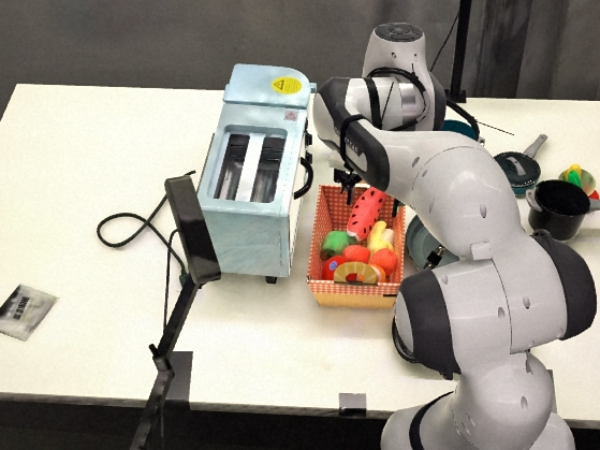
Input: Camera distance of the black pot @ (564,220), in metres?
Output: Maybe 2.02 m.
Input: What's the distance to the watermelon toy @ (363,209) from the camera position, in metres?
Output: Estimated at 2.01 m.
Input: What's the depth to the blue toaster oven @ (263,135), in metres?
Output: It's roughly 2.05 m from the lens.
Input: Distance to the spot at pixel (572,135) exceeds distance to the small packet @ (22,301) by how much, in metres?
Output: My estimate is 0.35 m.
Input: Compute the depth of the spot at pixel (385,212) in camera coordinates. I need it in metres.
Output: Roughly 2.08 m.
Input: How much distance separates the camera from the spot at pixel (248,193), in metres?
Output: It's about 1.93 m away.
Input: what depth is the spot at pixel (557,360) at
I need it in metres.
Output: 1.87 m from the camera.
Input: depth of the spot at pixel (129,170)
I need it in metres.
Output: Depth: 2.25 m.
